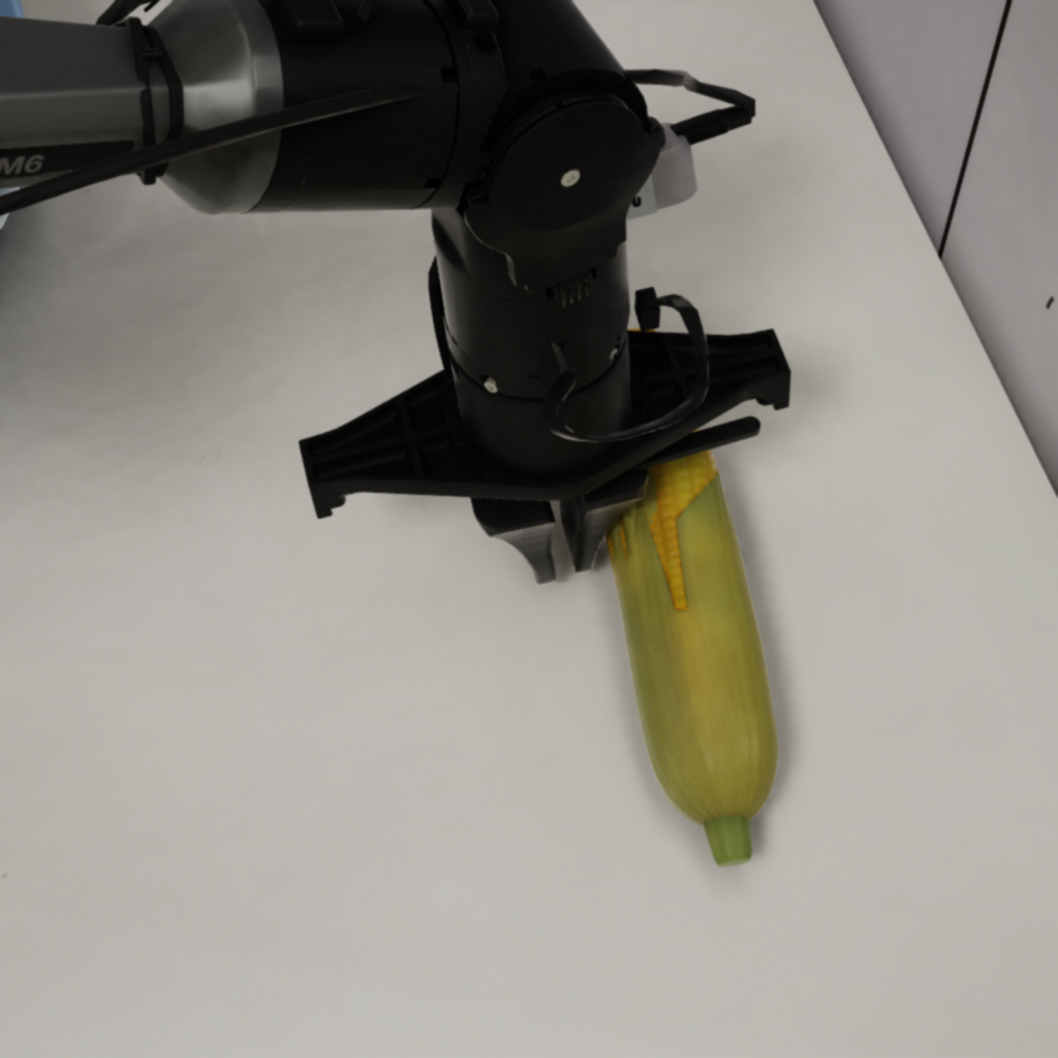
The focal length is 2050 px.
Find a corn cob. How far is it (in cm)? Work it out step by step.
Location: (718, 661)
Endpoints: (631, 676), (763, 649)
Apparent size = sqrt((763 - 631)^2 + (676 - 649)^2) = 135 px
Real size: about 4.7 cm
Distance from the camera = focal length * real size / apparent size = 2050 * 4.7 / 135 = 71.4 cm
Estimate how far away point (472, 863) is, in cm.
71.7
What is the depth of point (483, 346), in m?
0.615
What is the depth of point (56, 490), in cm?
78.7
